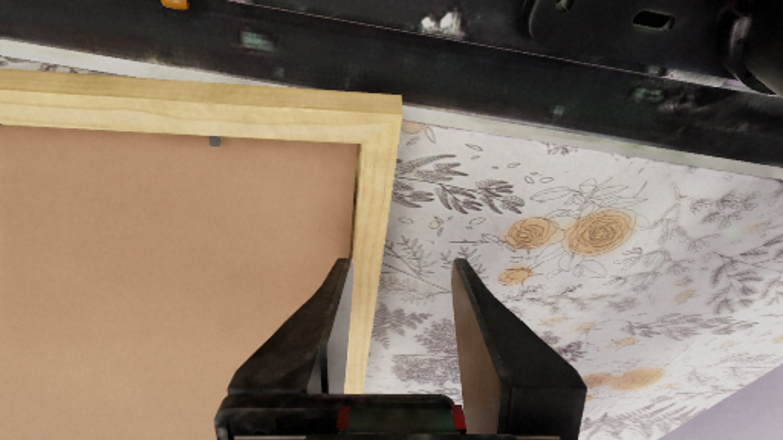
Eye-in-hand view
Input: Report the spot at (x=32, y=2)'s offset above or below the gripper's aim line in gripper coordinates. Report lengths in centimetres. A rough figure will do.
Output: 11 centimetres up
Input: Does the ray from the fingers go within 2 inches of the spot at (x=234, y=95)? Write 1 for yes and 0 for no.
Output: 0
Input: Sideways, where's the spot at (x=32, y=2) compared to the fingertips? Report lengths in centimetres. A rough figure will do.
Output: 14 centimetres to the left
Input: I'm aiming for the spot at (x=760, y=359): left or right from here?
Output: right
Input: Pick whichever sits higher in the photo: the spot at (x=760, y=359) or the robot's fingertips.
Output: the robot's fingertips
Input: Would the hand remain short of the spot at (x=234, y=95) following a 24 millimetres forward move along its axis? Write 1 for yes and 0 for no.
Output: 0
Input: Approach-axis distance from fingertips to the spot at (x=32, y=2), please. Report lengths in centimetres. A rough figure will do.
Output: 2 centimetres
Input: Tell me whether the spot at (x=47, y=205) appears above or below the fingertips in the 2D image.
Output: above
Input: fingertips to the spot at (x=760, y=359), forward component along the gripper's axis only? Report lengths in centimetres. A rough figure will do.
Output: 15 centimetres
